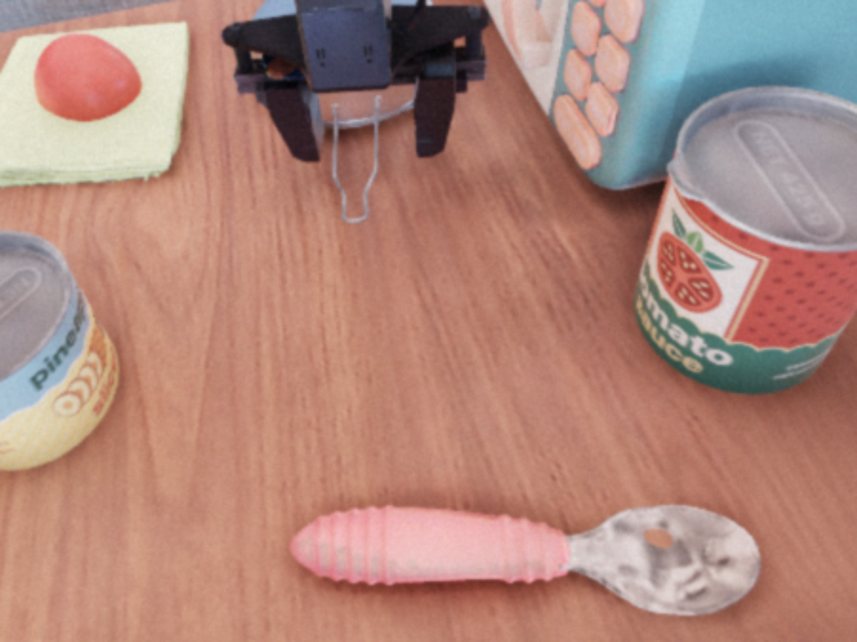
Q1. camera to the spoon distance pls
A1. about 245 mm

Q2. I'm about to grab the red tomato located at [101, 88]. How wide is it?
A2. about 51 mm

Q3. From where this photo was taken, how far away is the green folded cloth?
A3. about 385 mm

Q4. Given the red tomato located at [101, 88] and the tomato sauce can located at [800, 249], return the one closer to the camera.
A4. the tomato sauce can

